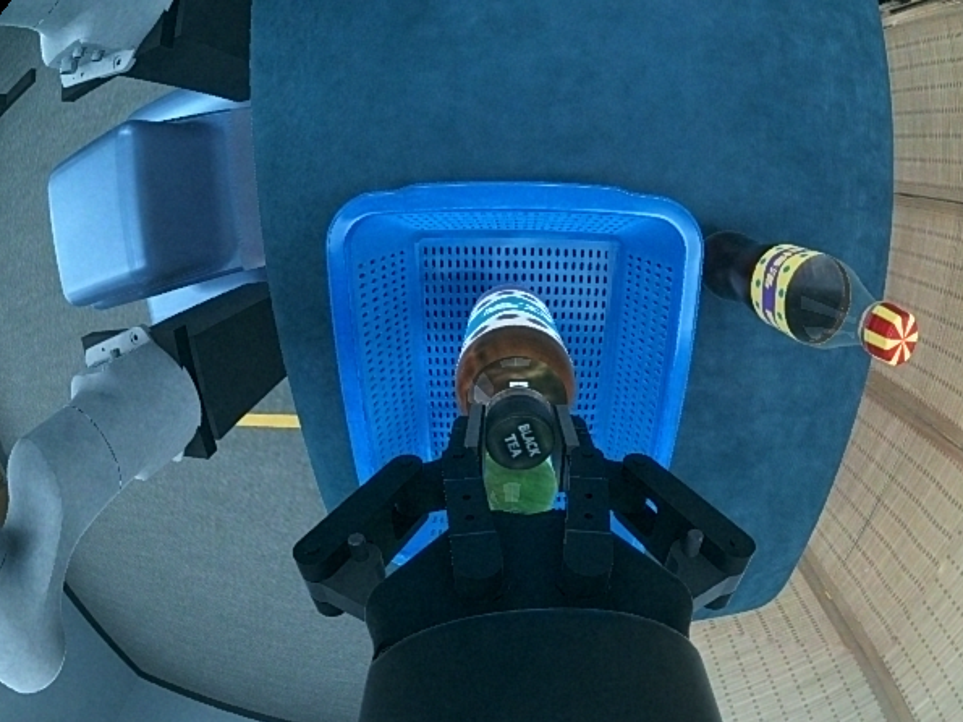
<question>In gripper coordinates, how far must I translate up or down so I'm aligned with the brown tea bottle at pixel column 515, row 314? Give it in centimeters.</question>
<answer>up by 3.3cm</answer>
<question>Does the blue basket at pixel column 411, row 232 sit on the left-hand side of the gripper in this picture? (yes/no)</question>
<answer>yes</answer>
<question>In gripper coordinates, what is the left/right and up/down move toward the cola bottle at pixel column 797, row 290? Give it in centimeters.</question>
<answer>right by 17.3cm; up by 6.0cm</answer>
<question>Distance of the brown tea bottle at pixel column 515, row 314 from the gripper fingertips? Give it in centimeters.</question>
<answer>about 7.8cm</answer>
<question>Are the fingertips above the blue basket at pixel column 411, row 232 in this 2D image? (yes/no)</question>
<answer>no</answer>
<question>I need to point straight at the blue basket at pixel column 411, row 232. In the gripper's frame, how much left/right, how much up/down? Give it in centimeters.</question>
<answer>left by 8.7cm; up by 7.1cm</answer>
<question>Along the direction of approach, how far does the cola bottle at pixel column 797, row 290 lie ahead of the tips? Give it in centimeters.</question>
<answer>about 5.7cm</answer>
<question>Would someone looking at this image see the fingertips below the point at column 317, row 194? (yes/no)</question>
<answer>yes</answer>
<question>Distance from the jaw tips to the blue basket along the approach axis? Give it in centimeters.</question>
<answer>about 22.0cm</answer>
